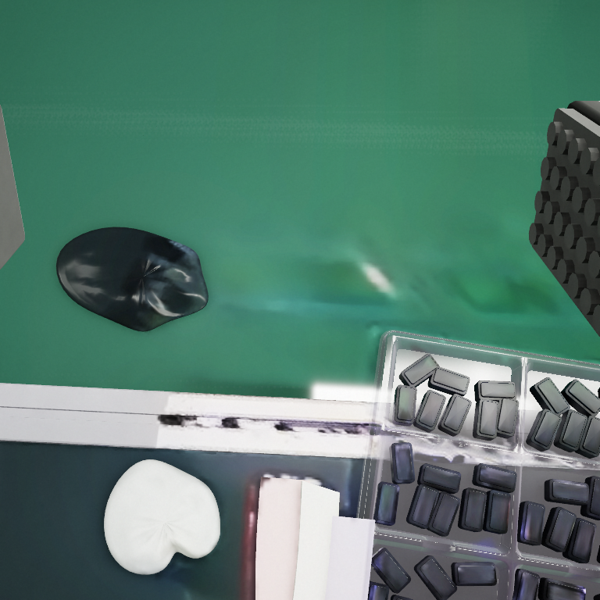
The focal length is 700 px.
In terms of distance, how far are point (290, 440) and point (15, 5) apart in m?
0.47

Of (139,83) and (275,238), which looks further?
(139,83)

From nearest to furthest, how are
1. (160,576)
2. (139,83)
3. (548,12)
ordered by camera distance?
1. (160,576)
2. (139,83)
3. (548,12)

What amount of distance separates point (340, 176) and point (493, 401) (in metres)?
0.22

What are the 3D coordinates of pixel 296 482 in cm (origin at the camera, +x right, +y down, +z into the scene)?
(-0.2, 12.8, 48.9)

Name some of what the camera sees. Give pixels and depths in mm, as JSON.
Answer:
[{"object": "white cloth", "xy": [151, 491], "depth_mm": 475}]

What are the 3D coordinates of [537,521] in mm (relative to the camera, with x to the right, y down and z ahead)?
(159, 148, 469)

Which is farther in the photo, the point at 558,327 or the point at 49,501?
the point at 558,327

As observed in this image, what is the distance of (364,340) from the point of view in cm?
53.0

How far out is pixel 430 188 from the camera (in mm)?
579

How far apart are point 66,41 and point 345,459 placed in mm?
438

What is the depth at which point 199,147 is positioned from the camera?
1.928ft

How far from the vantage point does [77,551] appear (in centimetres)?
47.3

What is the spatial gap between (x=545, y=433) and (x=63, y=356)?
35.2cm

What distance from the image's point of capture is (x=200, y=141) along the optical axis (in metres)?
0.59

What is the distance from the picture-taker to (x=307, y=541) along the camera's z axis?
47.1 cm

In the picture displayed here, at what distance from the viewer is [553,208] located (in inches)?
3.65

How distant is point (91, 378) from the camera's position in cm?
51.4
